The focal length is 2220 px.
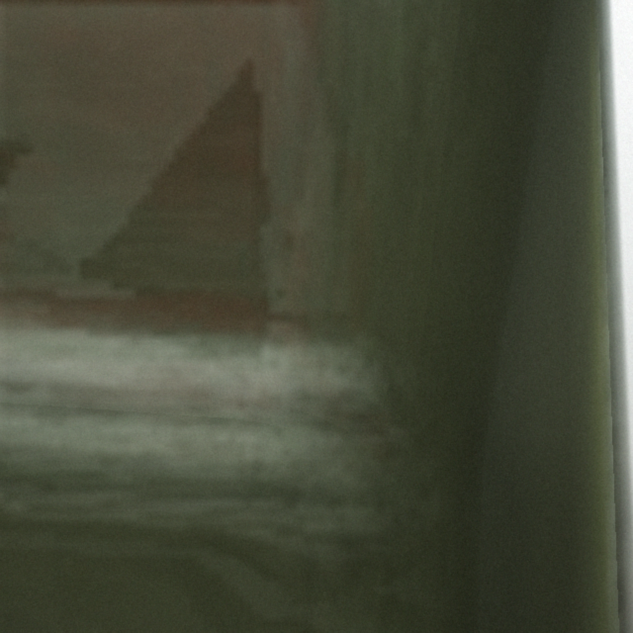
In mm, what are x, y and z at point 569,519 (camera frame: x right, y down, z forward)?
(30, 24, 265)

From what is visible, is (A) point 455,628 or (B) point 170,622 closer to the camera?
(A) point 455,628

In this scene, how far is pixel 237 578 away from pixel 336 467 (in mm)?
32

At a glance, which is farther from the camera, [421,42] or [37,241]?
[37,241]

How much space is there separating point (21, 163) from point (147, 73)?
3.6 cm

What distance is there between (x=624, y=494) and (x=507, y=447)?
14.4cm

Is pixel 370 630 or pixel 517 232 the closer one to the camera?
pixel 517 232

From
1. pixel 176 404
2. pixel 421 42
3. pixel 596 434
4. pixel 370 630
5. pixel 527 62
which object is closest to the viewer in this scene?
pixel 596 434

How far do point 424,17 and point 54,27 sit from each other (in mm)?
74

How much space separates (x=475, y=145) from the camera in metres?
0.413

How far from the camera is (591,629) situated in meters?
0.232

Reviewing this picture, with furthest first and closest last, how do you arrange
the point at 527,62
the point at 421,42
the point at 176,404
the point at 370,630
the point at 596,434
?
the point at 176,404, the point at 370,630, the point at 421,42, the point at 527,62, the point at 596,434

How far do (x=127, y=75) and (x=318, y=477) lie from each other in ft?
0.314

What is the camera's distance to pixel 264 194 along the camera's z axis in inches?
17.83

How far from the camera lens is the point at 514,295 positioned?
0.391 meters

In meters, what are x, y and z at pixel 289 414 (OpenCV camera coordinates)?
(-0.006, 0.021, 0.475)

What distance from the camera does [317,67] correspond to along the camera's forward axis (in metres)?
0.431

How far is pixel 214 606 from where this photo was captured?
0.452m

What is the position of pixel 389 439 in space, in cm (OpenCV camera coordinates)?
(1.5, 2.6, 46.4)

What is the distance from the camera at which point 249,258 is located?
464mm

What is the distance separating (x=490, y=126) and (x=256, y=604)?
0.373 ft

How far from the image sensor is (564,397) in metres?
0.285

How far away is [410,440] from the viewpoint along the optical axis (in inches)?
18.13
